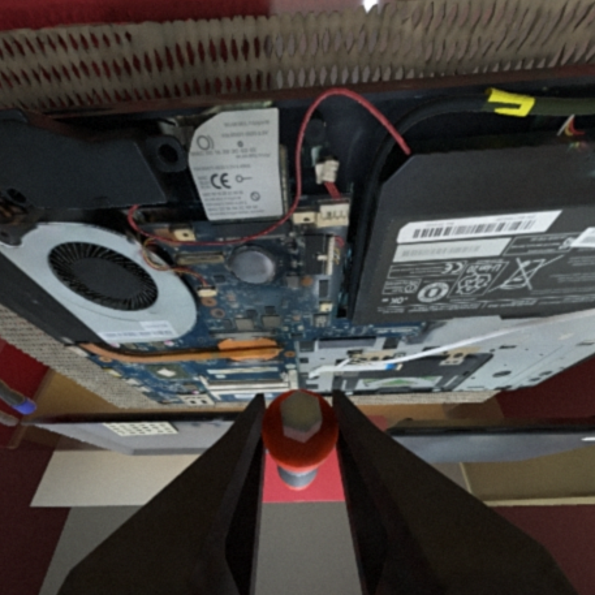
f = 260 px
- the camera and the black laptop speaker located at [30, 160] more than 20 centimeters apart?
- nope
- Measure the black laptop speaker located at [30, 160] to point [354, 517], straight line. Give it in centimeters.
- 14.7 centimeters
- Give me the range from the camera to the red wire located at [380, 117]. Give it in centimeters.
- 8.1 centimeters
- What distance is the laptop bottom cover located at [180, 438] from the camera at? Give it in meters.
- 0.408 meters
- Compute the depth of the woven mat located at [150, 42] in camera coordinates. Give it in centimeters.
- 8.3 centimeters
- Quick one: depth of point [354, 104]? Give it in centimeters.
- 9.0 centimeters
